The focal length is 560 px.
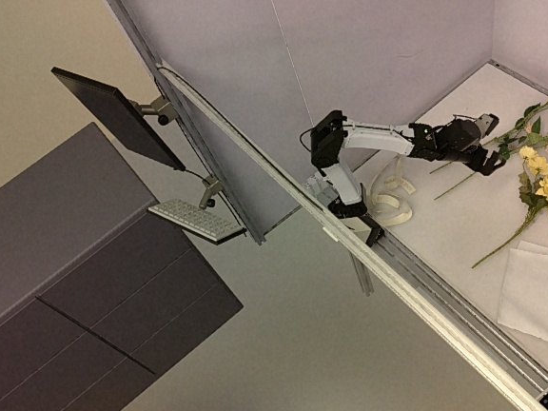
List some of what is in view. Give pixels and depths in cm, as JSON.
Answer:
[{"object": "pale pink flowers", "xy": [536, 127], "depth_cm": 169.8}, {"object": "keyboard", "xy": [208, 227], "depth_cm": 142.6}, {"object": "cream ribbon", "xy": [390, 200], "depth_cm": 175.0}, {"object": "yellow flowers", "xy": [536, 204], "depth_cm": 157.7}]

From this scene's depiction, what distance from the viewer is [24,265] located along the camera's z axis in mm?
1806

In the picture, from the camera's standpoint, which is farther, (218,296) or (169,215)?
(218,296)

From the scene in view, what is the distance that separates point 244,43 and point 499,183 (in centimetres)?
88.2

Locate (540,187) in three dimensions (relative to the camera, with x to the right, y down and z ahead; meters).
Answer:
(0.768, -0.051, 1.598)

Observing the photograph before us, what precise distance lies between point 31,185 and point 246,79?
0.997 metres

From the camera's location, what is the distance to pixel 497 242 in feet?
5.208

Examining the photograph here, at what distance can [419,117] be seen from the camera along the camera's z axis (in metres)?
1.911

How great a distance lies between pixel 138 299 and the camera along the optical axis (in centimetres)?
204.6

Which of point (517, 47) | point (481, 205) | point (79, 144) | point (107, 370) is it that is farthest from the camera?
point (107, 370)

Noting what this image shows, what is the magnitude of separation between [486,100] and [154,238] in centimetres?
120.3

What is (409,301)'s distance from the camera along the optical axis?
772 mm

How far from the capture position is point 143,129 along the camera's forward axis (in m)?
1.224

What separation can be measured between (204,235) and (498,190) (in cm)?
89.6

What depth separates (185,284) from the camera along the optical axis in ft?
7.101

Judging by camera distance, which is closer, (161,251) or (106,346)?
(161,251)

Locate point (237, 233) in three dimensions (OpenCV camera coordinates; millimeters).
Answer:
(-93, 71, 1441)

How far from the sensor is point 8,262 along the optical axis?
1.833 m
